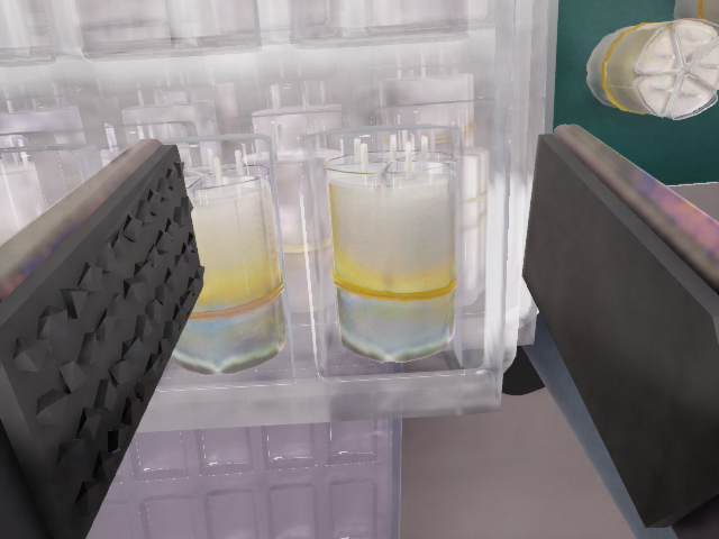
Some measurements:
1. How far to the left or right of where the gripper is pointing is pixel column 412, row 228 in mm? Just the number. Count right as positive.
15
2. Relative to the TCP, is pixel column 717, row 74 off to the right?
Yep
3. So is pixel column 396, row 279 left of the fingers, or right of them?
right
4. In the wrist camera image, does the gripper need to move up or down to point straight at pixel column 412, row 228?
down
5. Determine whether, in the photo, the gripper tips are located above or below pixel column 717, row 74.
Below
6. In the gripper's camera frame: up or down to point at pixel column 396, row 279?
down
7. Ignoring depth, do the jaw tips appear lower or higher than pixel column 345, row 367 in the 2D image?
Higher
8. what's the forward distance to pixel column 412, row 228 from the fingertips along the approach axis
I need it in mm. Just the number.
62
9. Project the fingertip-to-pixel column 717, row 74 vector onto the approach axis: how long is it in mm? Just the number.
167
